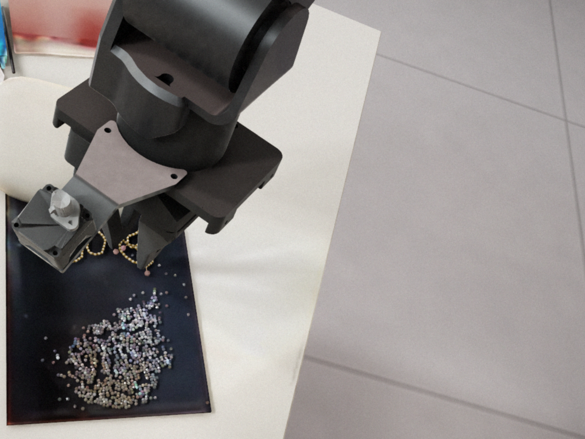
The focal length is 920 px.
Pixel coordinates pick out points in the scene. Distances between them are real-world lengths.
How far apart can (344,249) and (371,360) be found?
0.712 ft

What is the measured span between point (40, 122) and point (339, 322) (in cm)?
95.6

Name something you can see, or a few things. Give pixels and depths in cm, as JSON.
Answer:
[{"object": "black board", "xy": [84, 303], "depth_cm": 51.8}]

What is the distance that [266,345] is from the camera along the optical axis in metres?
0.543

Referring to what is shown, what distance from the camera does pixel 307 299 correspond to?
57.5 centimetres

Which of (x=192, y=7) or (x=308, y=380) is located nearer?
(x=192, y=7)

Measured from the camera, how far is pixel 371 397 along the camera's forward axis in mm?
1408

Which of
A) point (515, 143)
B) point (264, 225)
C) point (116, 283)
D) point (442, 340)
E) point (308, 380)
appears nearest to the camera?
point (116, 283)

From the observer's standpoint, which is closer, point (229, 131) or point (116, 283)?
point (229, 131)

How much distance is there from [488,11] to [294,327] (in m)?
1.815

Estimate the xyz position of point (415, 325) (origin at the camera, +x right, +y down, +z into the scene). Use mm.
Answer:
(203, 175, 1526)

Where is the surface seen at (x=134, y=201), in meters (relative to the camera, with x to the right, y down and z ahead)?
(-0.073, -0.008, 0.424)

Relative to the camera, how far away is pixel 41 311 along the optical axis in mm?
505

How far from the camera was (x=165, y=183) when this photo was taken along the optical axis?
1.428 ft

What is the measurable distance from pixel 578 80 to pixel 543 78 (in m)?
0.103

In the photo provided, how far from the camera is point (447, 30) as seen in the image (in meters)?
2.109

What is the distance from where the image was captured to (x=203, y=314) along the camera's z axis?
54.2 cm

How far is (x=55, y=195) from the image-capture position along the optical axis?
38.1cm
